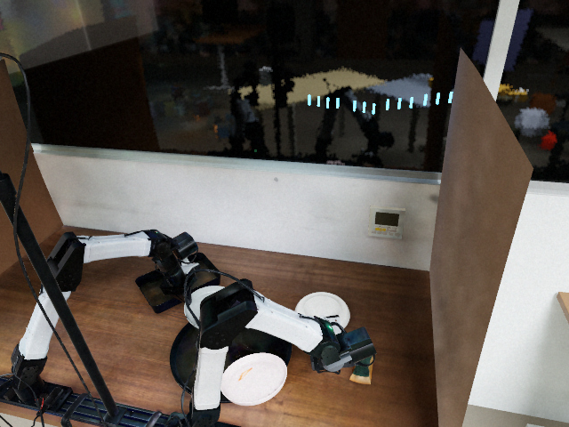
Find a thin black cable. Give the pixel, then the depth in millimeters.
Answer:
[29, 133], 624 millimeters

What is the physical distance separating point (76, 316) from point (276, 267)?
2.336ft

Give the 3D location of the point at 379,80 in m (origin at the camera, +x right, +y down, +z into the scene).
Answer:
(0.289, -0.405, 1.237)

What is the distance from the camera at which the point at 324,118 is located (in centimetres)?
134.5

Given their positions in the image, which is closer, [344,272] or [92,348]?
[92,348]

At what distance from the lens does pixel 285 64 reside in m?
1.284

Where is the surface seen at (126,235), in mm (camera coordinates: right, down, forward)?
(-430, 60, 1124)

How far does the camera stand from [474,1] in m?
1.069

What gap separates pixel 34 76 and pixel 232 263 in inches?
40.19

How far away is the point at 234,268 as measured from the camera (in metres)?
1.575

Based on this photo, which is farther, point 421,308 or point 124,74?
point 124,74

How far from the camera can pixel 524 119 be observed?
1189 millimetres

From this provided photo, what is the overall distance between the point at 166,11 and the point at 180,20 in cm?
4.8

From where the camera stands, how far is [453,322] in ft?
2.874

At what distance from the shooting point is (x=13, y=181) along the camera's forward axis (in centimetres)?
163.1

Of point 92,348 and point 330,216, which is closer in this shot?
point 92,348

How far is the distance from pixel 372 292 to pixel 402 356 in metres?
0.276

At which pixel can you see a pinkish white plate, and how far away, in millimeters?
(259,376), 1137 millimeters

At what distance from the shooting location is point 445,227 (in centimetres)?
111.2
